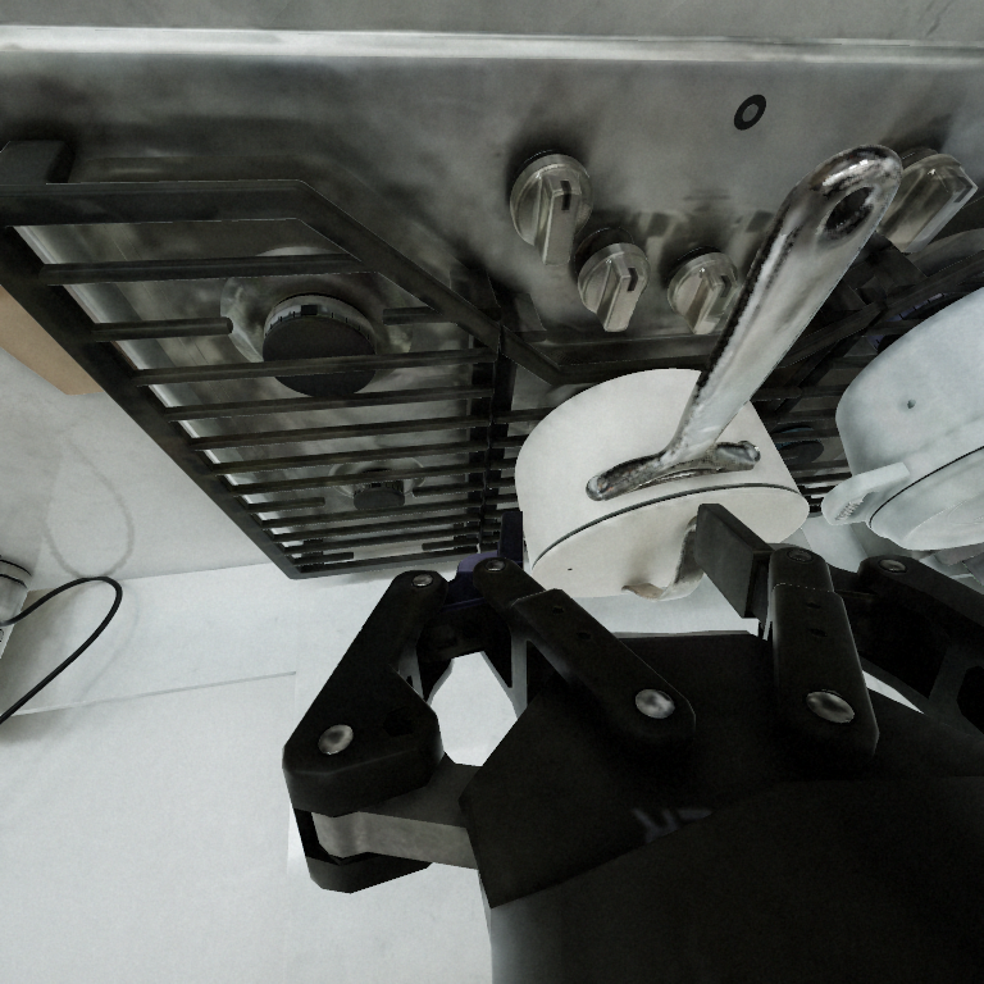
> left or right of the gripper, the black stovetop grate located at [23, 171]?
Left
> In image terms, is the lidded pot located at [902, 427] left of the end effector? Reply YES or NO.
NO
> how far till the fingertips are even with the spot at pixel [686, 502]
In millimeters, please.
Approx. 98 mm
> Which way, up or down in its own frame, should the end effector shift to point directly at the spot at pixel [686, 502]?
Down
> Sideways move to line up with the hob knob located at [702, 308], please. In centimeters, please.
Right: 9.0 cm
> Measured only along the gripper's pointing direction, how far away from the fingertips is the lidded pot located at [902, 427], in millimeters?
Approx. 181 mm
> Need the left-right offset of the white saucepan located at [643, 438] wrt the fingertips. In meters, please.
Right: 0.048 m
